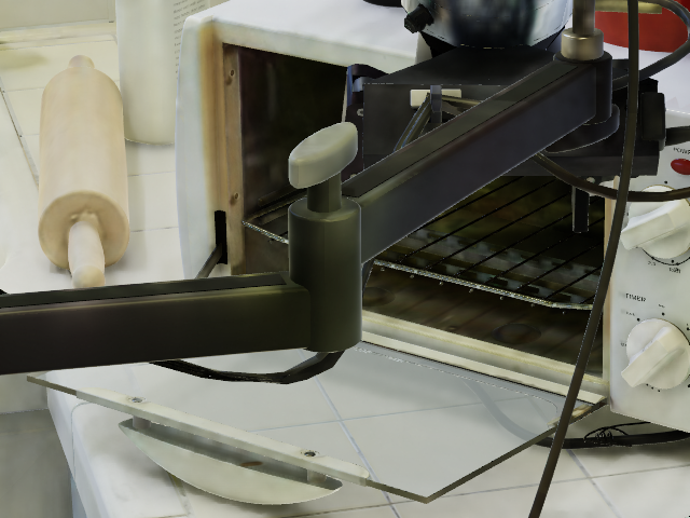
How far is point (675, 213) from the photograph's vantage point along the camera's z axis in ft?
4.734

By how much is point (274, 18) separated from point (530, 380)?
0.853ft

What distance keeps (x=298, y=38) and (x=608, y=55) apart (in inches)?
19.25

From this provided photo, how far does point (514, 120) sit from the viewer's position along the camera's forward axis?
105.1 centimetres

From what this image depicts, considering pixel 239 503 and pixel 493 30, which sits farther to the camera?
pixel 239 503

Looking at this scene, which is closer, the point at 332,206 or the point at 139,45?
the point at 332,206

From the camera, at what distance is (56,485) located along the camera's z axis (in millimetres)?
1764

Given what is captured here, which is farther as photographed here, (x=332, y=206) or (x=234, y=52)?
(x=234, y=52)

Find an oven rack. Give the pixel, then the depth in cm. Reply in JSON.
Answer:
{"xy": [425, 273], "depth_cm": 159.1}

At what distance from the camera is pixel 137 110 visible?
2.028m

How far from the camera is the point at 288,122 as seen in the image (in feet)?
5.557

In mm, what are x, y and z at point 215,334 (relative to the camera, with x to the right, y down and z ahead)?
(-44, 25, 944)

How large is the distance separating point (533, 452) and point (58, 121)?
1.747ft

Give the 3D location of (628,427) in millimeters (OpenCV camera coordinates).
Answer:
(159, 95, 1561)

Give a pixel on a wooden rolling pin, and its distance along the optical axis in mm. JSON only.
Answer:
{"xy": [87, 131], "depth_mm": 1892}

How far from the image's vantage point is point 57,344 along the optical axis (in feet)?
3.051

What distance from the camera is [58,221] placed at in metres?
1.786

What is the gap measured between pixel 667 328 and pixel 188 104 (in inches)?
13.25

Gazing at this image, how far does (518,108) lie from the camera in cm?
105.5
